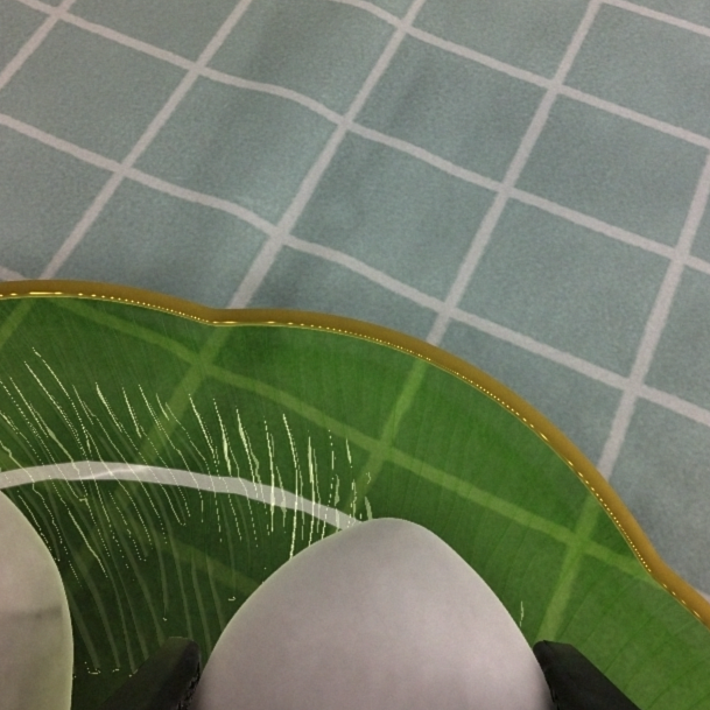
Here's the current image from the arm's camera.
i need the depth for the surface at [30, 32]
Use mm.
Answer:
approximately 221 mm
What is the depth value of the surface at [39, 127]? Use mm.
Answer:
approximately 208 mm
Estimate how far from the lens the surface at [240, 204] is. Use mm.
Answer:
approximately 197 mm
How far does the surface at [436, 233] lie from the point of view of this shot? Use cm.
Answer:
approximately 20 cm
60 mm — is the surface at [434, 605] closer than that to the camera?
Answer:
no
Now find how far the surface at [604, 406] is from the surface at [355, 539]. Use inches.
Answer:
approximately 4 in
